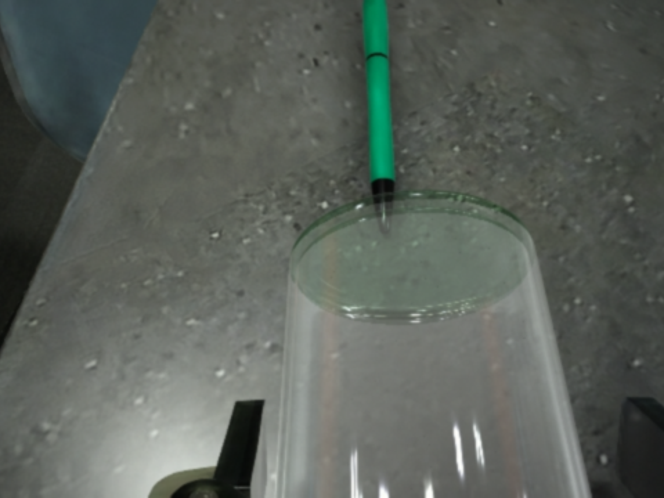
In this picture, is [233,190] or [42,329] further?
[233,190]

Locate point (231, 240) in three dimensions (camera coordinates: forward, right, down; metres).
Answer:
(0.251, -0.039, -0.004)

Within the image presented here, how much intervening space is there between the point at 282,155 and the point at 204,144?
0.034 meters

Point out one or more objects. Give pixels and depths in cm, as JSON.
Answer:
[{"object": "green pen", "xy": [381, 168], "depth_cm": 25.8}]

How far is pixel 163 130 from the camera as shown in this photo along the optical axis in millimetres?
277

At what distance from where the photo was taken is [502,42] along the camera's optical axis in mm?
311

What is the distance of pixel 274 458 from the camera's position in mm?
210

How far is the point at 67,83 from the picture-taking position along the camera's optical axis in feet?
1.928

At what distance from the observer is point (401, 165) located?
0.272m

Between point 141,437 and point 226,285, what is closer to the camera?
point 141,437

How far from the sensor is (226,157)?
271 millimetres

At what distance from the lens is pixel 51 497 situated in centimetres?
20.2

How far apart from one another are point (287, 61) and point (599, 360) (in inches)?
7.41

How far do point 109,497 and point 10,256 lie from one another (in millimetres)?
1287

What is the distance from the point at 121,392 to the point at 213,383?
0.103 ft

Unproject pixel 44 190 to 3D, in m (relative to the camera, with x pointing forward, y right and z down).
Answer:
(1.423, -0.639, -0.131)

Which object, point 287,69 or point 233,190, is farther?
point 287,69

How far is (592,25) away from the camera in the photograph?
1.048ft
